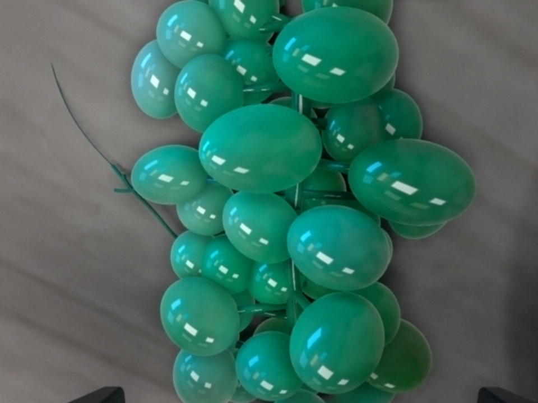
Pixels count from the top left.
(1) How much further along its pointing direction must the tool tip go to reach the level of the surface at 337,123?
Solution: about 0.7 centimeters
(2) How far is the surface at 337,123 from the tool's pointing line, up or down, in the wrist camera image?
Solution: up 6.0 centimeters
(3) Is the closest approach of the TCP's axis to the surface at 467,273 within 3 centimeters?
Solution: no
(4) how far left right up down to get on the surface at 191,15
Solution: left 2.1 centimeters, up 8.0 centimeters
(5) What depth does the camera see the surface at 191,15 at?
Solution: about 8.7 centimeters
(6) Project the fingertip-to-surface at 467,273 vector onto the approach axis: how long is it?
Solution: about 2.8 centimeters
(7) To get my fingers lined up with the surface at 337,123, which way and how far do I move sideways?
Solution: right 0.7 centimeters
